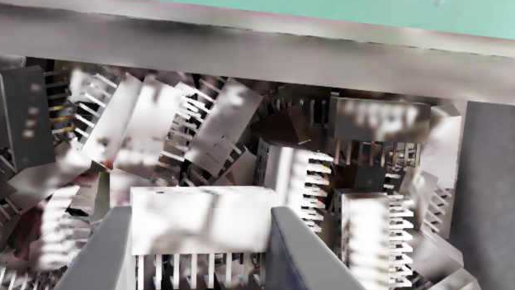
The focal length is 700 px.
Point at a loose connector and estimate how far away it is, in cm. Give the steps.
Location: (246, 217)
Opposite edges: (132, 238), (270, 237)
Span in the image = sqrt((270 - 132)^2 + (238 - 237)^2) = 138 px
True span ≈ 2.0 cm
Depth = focal length * true span / span in the image = 700 * 2.0 / 138 = 10.1 cm
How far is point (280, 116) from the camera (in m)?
0.16
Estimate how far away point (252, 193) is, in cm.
9.9
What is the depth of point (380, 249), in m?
0.15
